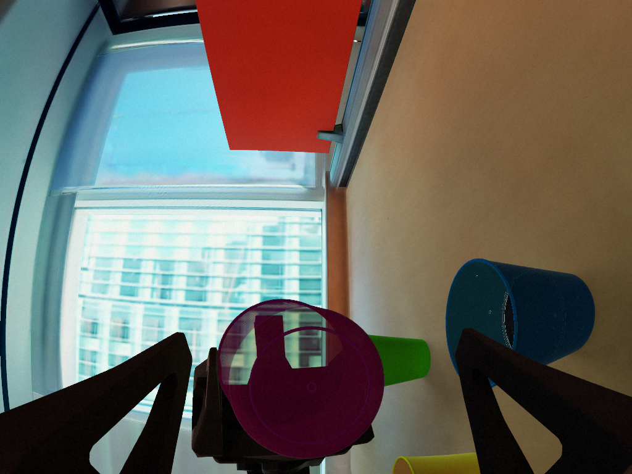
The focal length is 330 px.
Question: Now determine: the spot at pixel (444,139) or the spot at pixel (475,358), which is farther from the camera?
Answer: the spot at pixel (444,139)

Question: Now determine: the purple plastic cup at (315,399) or the spot at pixel (553,240), which is farther from the camera?
Answer: the spot at pixel (553,240)

Question: Now determine: the spot at pixel (159,347) or the spot at pixel (616,339), which is farther from the camera?
Answer: the spot at pixel (616,339)

